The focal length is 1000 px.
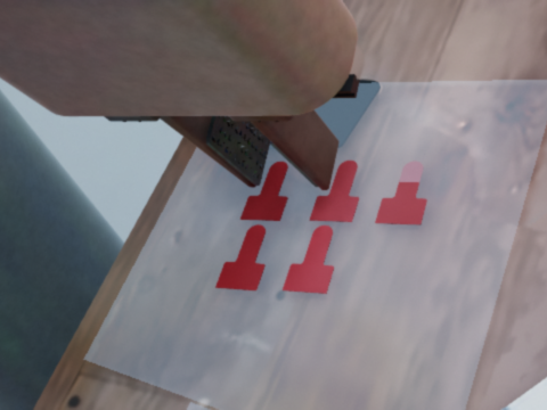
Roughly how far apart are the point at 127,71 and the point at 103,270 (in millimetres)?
371

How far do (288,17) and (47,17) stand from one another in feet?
0.261

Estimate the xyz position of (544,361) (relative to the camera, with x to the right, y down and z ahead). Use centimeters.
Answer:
(10.6, 6.2, 39.3)

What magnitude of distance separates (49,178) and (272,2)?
0.384m

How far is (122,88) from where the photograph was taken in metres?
0.372

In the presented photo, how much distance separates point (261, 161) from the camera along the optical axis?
48.4cm

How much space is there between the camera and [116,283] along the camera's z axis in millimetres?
501

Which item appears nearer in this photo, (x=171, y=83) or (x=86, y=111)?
(x=171, y=83)

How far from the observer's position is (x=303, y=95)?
35.1cm

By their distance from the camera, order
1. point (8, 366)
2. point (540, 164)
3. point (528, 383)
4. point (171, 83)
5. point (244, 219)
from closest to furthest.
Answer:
point (171, 83) → point (528, 383) → point (540, 164) → point (244, 219) → point (8, 366)

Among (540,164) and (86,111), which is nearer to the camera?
(86,111)

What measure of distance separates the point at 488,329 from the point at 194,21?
0.187m

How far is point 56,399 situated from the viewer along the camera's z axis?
470 mm

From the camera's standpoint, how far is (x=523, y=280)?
41.9 cm

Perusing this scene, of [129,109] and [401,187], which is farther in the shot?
[401,187]

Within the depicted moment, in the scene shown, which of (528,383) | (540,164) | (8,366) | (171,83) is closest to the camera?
(171,83)

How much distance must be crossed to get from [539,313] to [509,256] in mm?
31

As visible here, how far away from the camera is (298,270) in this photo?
460 mm

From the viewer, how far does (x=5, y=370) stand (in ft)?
2.214

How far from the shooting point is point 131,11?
31.0 cm

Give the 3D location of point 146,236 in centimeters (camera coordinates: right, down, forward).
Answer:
(-6.6, 1.6, 51.4)

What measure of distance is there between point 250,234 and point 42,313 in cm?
23.6

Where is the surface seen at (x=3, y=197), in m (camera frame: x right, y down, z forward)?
(-0.166, -0.005, 0.614)
